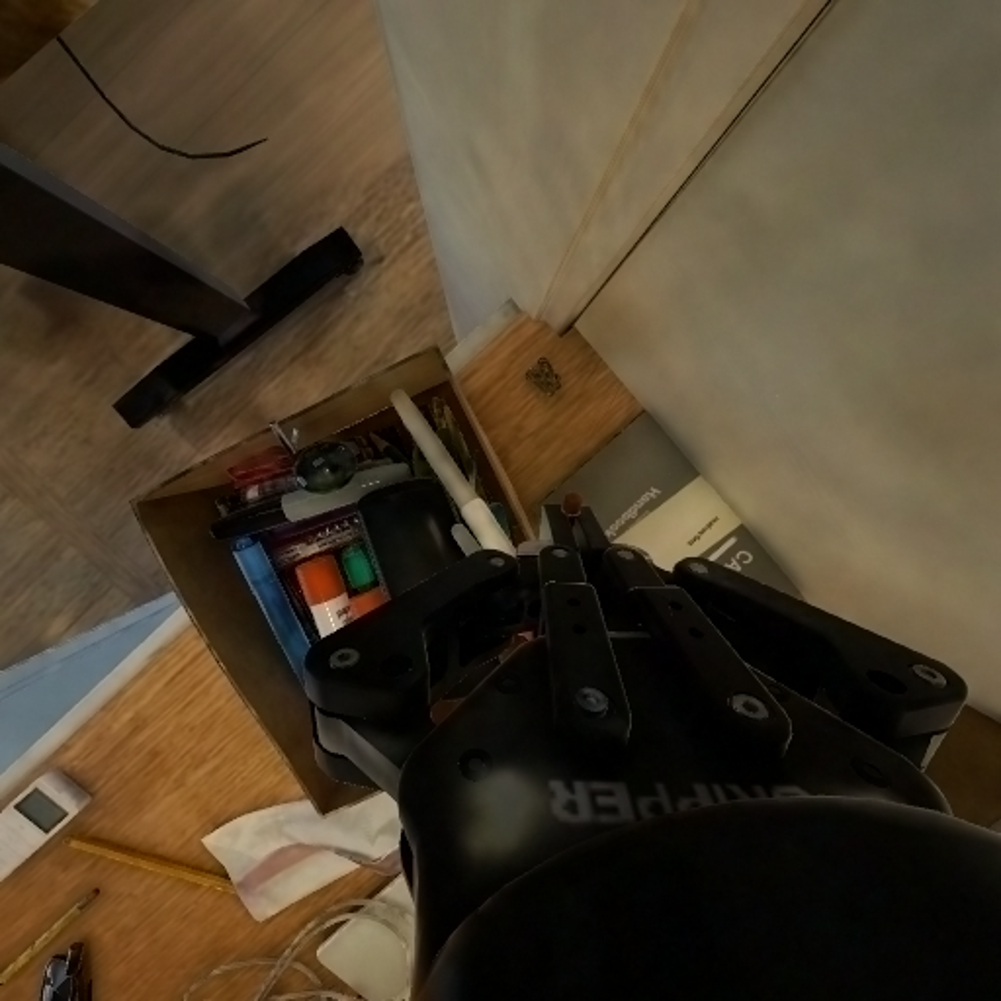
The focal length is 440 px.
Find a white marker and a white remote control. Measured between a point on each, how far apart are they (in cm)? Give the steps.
White marker: at (436, 454), depth ≈ 27.7 cm
White remote control: at (42, 804), depth ≈ 36.1 cm
Gap in the image plane ≈ 43.9 cm
Depth gap = 36.1 - 27.7 = 8.4 cm
Straight-line distance = sqrt(gap in the image plane^2 + depth gap^2) = sqrt(43.9^2 + 8.4^2) = 44.7 cm
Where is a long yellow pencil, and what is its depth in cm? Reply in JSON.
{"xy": [22, 958], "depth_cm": 38.7}
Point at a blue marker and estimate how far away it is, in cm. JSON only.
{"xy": [274, 607], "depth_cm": 28.7}
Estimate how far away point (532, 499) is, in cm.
36.5
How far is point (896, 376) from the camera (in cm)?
14.9
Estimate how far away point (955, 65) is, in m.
0.086
